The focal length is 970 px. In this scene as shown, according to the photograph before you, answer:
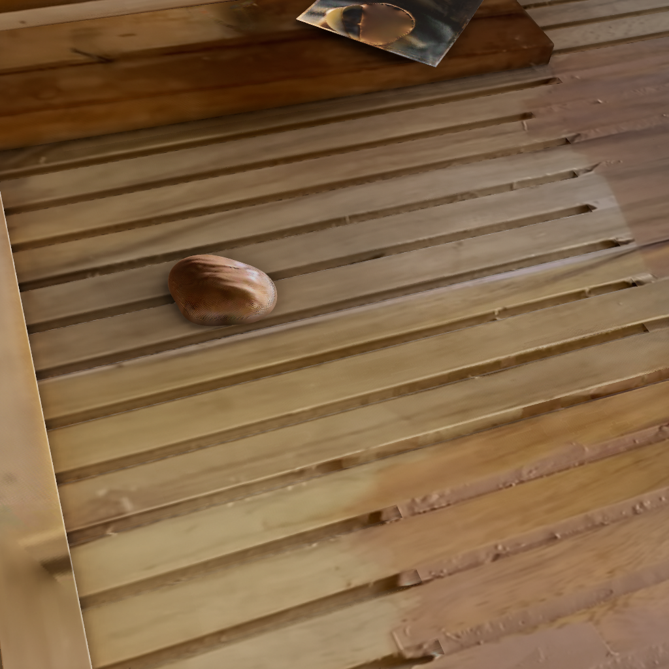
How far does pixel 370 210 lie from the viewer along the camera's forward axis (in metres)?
0.540

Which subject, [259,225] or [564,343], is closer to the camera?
[564,343]

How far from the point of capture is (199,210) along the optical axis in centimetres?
53.4

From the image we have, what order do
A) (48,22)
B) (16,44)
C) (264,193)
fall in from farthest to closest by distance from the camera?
(48,22), (16,44), (264,193)

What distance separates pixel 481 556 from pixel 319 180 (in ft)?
0.815

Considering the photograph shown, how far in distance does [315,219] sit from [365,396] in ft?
0.409

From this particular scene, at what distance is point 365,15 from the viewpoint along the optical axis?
633 mm

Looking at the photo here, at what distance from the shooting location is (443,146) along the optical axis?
1.911 ft

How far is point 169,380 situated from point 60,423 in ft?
0.171

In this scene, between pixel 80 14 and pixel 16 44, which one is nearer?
pixel 16 44

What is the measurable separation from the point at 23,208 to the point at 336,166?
176 mm

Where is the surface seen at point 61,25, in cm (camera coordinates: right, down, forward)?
(-16.9, -19.2, 60.1)

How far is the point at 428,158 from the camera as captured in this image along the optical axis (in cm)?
57.4

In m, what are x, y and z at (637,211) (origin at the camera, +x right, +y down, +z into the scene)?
(0.172, -0.070, 0.550)

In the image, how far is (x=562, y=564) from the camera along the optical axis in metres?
0.396

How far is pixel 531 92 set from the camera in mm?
626

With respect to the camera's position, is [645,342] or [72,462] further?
[645,342]

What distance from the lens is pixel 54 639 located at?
35.7cm

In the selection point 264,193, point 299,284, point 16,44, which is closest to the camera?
point 299,284

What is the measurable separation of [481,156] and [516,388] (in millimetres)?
180

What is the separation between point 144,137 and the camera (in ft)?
1.884

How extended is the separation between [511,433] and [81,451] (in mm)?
191

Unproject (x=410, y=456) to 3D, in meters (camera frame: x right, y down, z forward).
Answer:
(0.034, 0.054, 0.428)
